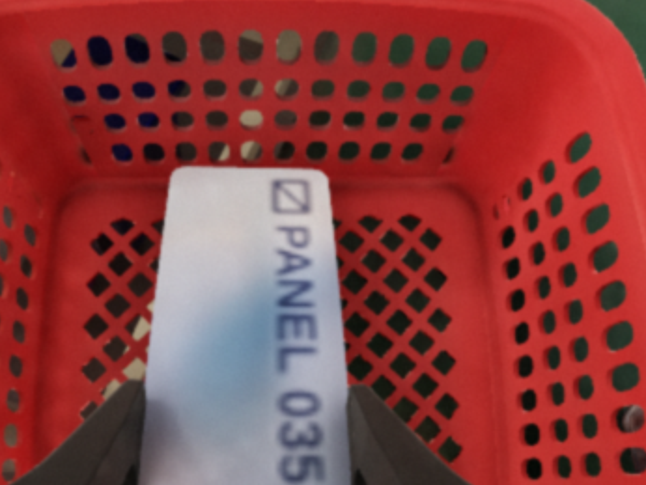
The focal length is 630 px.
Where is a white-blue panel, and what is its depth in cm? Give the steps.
Pixel: (256, 379)
Opposite edges: (147, 352), (345, 352)
Span in the image = 345 - 147 = 198 px
Actual span ≈ 3.6 cm
Distance = focal length · actual span / span in the image = 630 · 3.6 / 198 = 11.5 cm
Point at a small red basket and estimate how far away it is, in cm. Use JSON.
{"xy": [523, 92], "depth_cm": 13.8}
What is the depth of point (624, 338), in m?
0.153
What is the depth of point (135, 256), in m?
0.162
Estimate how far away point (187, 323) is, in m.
0.117
